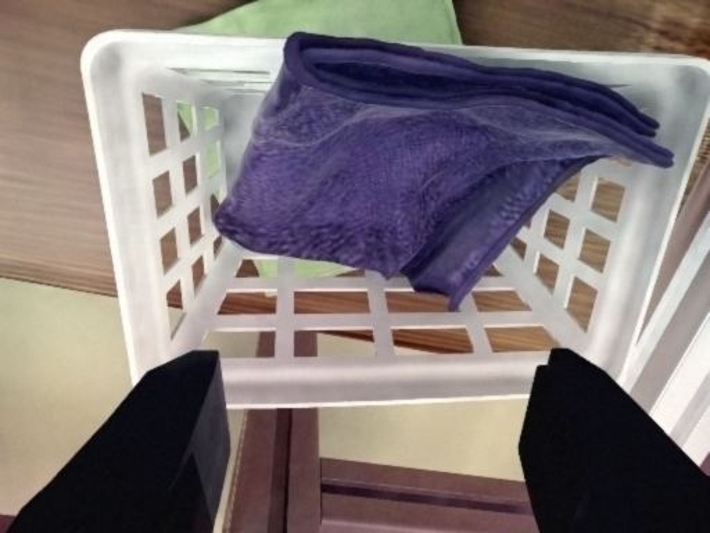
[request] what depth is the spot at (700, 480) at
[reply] Approximately 6.9 cm
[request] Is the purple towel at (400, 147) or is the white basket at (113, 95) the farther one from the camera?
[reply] The purple towel
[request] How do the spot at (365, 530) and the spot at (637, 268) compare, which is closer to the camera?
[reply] The spot at (637, 268)
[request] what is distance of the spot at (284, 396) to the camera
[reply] Approximately 15.9 cm
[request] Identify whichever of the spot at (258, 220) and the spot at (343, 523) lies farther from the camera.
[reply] The spot at (343, 523)
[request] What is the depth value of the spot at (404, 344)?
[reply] Approximately 24.5 cm
